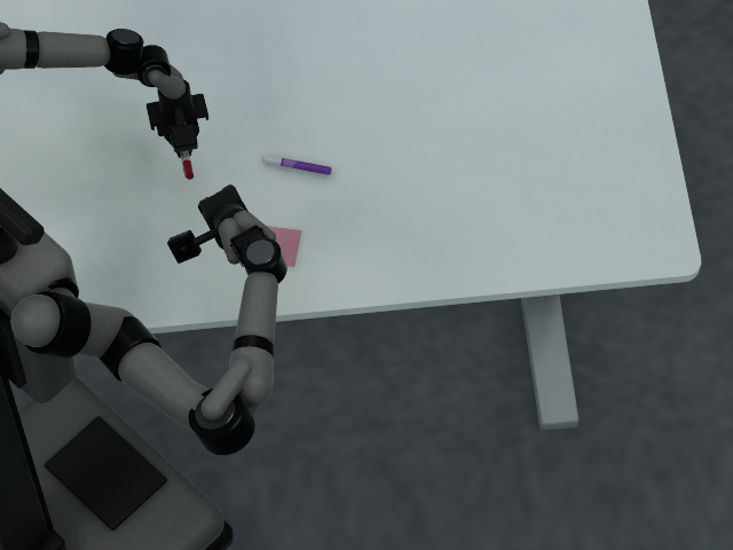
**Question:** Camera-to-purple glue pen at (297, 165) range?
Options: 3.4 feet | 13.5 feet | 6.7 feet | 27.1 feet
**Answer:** 13.5 feet

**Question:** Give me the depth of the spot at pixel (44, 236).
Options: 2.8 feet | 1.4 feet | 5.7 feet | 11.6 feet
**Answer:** 11.6 feet

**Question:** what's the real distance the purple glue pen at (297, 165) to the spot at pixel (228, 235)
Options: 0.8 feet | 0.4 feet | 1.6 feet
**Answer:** 1.6 feet

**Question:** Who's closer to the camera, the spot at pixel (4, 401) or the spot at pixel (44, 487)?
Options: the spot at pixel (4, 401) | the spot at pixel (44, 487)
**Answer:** the spot at pixel (4, 401)

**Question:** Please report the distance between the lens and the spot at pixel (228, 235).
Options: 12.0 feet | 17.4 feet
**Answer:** 12.0 feet

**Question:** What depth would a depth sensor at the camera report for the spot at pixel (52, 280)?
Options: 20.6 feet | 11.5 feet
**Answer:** 11.5 feet

